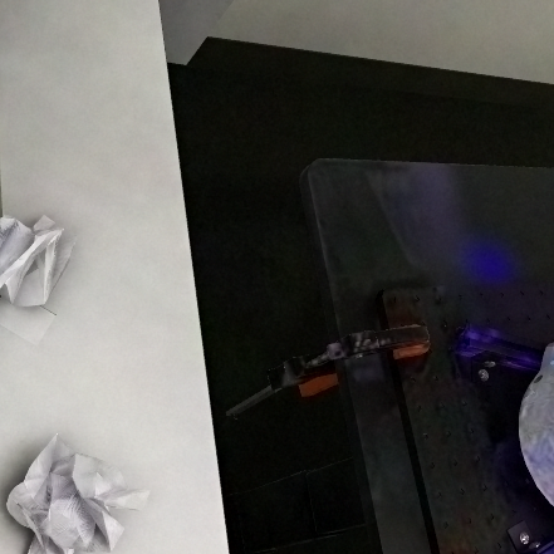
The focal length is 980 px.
The depth of the spot at pixel column 157, row 481 is 63 cm.
The real-world distance between the spot at pixel column 295, row 552 and the spot at pixel column 205, row 347 is approximately 36 cm.
The vector from the spot at pixel column 447, row 538 to the spot at pixel column 155, row 176 has a length of 40 cm.
